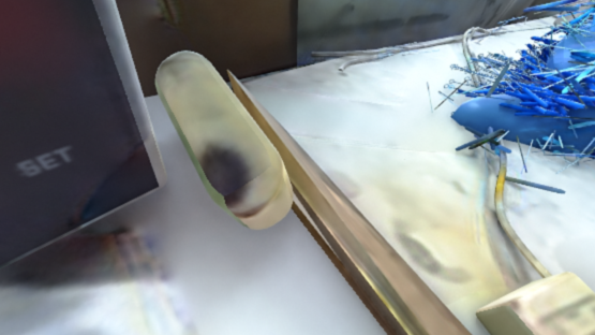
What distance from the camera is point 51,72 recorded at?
0.081 meters

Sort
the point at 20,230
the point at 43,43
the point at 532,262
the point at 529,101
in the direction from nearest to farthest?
the point at 43,43 < the point at 20,230 < the point at 532,262 < the point at 529,101

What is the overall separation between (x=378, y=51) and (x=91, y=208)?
1.499 ft

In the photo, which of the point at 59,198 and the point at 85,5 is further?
the point at 59,198

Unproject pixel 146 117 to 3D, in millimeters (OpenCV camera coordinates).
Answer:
(-80, -25, 121)

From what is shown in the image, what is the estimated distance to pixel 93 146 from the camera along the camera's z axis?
105 millimetres

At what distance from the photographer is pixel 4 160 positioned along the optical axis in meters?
0.082

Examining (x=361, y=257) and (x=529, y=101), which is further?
(x=529, y=101)

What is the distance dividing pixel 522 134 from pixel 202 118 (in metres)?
0.387

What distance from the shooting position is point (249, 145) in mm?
118

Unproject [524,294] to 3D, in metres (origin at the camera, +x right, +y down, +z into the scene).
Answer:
(0.141, 0.083, 0.170)

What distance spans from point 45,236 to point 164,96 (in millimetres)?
102

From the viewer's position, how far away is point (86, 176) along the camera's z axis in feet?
0.362

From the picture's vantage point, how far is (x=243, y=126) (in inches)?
4.98

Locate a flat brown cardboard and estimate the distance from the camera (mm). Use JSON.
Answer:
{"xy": [435, 332], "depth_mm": 142}

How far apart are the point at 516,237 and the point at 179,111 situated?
0.281 meters

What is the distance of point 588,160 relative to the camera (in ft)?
1.164

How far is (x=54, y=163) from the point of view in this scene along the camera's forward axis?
0.314 feet
